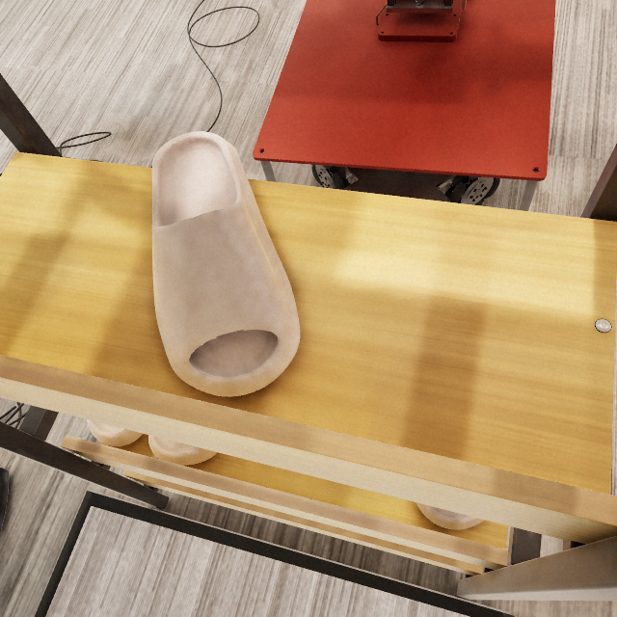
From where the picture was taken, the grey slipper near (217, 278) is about 40.3 centimetres away.
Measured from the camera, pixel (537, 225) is 44.5 centimetres away.
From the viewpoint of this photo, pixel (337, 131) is 110.4 centimetres away.
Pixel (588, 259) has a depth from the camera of 42.5 centimetres.
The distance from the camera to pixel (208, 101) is 159.2 centimetres.
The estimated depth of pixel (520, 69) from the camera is 110.6 centimetres.
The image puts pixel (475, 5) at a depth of 121.7 centimetres.
